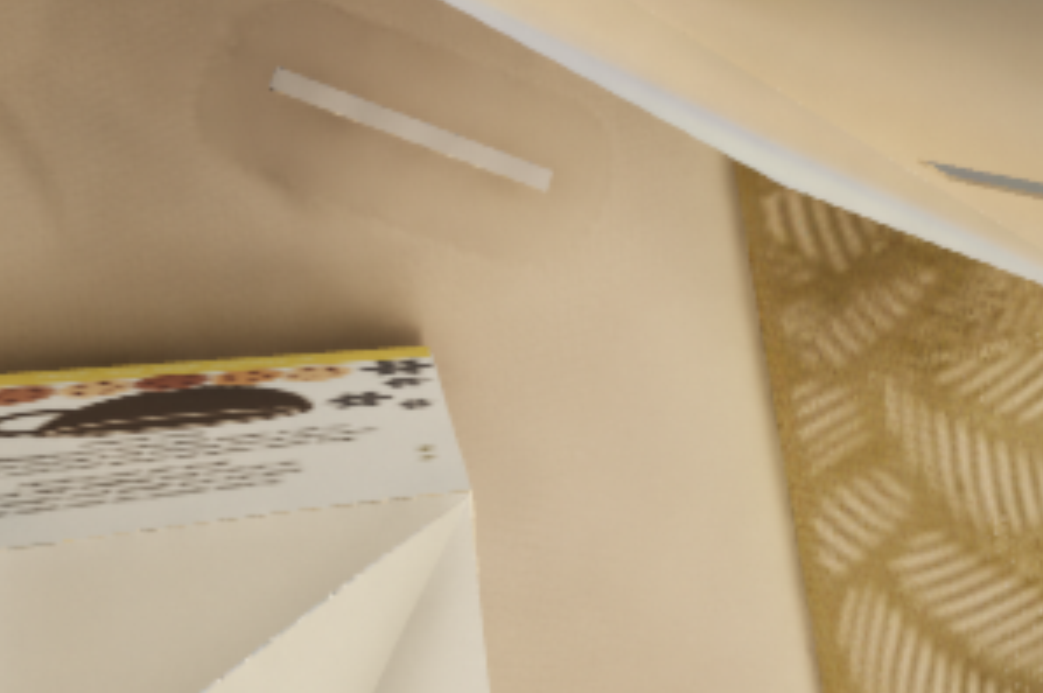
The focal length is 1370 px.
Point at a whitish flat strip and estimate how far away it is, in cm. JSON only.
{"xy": [278, 82], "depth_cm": 27.5}
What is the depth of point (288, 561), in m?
0.186
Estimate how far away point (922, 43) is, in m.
0.090
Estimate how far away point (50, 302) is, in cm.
27.5
